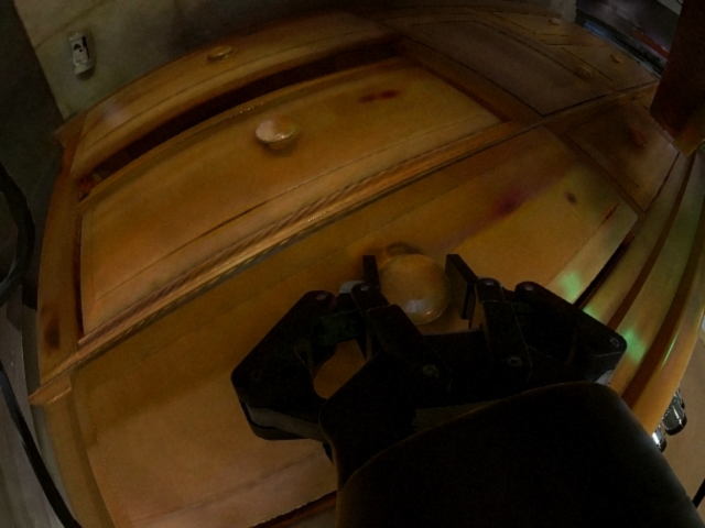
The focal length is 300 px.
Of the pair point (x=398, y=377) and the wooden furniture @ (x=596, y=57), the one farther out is the wooden furniture @ (x=596, y=57).
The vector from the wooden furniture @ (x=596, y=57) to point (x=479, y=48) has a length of 44.2cm.
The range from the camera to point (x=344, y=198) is 25.2cm.
